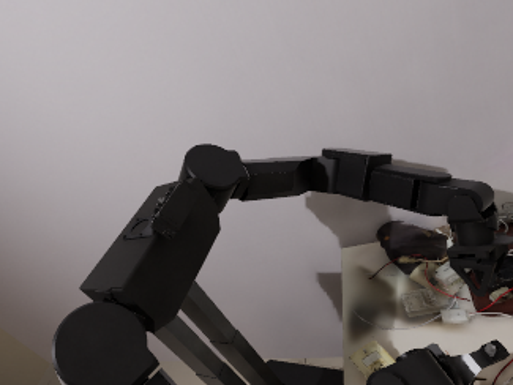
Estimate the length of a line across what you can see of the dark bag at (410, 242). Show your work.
Real size ≈ 14.8 cm
Edge pixels: (402, 271), (416, 225)
Size in pixels = √((416 − 402)² + (271 − 225)²) = 48 px
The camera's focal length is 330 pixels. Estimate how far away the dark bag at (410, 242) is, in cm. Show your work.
Depth = focal length × real size ÷ size in pixels = 330 × 14.8 ÷ 48 = 101.8 cm
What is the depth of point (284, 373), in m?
1.478
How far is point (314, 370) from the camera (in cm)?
142.0
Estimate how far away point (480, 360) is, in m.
0.512
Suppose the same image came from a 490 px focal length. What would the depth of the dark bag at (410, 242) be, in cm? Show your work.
Depth = focal length × real size ÷ size in pixels = 490 × 14.8 ÷ 48 = 151.1 cm
